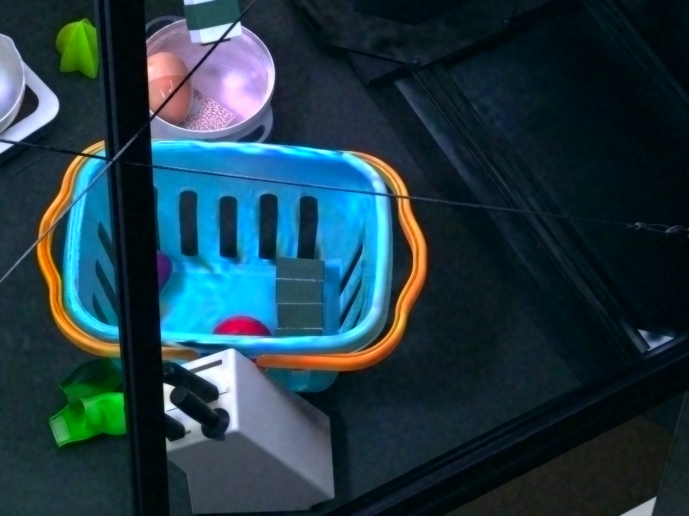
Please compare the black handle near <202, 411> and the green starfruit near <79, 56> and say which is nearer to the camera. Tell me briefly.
I'd say the black handle.
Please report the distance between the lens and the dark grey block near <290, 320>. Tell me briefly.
That's 2.17 m.
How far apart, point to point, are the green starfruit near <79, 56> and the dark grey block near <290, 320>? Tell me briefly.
Around 0.32 m, point to point.
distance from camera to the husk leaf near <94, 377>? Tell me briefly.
Looks like 2.15 m.
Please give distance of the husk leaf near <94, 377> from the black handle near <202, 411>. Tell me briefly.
It's about 0.18 m.
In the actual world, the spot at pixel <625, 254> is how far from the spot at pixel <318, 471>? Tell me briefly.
About 0.34 m, straight-line.
